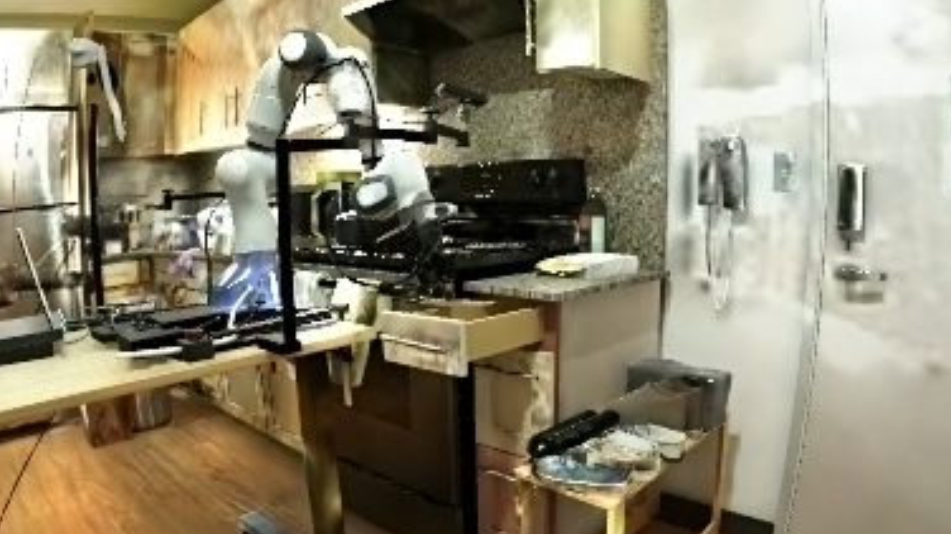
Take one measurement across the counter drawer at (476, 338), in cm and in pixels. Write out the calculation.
Real span ≈ 37.7 cm
Opposite edges: (384, 347), (543, 333)
Span in the image = √((543 - 384)² + (347 - 333)²) = 160 px
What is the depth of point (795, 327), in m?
1.668
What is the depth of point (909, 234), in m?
1.411
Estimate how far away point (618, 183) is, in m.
1.904
